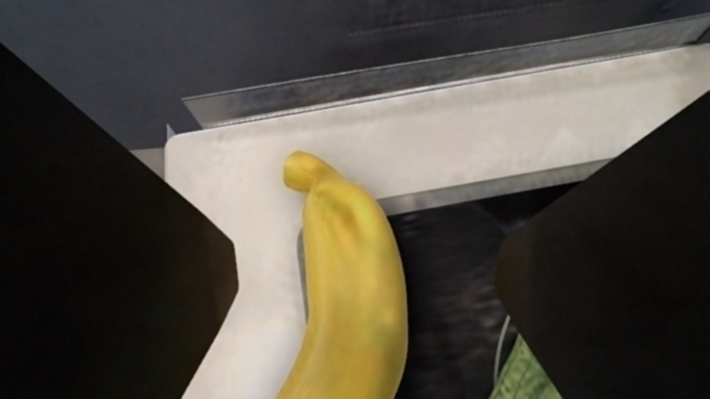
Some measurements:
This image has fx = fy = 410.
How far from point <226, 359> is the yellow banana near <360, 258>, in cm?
Measured in 3D, the distance from the yellow banana near <360, 258> to point <226, 359> is 5.9 cm.
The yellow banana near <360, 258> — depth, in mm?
The z-distance from the camera to the yellow banana near <360, 258> is 109 mm.
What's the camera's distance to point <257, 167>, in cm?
The estimated depth of point <257, 167> from the camera is 15.7 cm.
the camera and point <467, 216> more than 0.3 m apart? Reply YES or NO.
NO
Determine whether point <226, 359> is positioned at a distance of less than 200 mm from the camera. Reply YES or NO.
YES
